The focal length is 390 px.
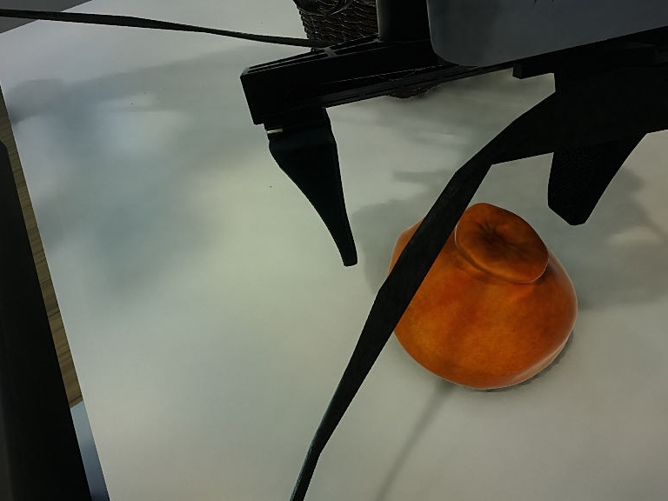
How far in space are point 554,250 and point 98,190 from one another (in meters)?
0.336

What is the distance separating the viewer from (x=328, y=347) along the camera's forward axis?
205 mm

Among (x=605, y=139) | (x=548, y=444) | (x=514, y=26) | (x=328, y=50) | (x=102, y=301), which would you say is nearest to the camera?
(x=514, y=26)

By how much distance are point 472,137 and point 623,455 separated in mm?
217

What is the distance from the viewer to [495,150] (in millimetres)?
107

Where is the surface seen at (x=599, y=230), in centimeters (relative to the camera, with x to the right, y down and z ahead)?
(15.2, -1.1, 23.7)

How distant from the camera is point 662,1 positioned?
2.76 inches

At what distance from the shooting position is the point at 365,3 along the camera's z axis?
0.869ft

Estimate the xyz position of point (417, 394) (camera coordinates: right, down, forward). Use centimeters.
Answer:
(3.9, 6.8, 18.7)

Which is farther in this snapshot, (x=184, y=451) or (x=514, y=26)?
(x=184, y=451)

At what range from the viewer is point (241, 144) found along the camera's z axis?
0.330 m

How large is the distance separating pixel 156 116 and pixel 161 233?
0.170 meters

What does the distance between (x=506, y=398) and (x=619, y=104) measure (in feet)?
0.419

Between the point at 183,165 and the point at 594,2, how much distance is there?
1.006ft

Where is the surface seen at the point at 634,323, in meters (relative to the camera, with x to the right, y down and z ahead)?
(0.145, 0.036, 0.200)

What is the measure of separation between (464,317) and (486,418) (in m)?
0.051

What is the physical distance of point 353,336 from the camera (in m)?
0.208

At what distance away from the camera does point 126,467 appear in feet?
0.575

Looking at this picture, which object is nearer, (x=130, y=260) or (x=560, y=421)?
(x=560, y=421)

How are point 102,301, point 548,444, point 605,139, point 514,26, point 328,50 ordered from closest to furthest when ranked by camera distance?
1. point 514,26
2. point 605,139
3. point 328,50
4. point 548,444
5. point 102,301

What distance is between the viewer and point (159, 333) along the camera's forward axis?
0.219m

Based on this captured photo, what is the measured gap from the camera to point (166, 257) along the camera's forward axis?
25.6 cm

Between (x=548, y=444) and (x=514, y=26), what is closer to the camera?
(x=514, y=26)
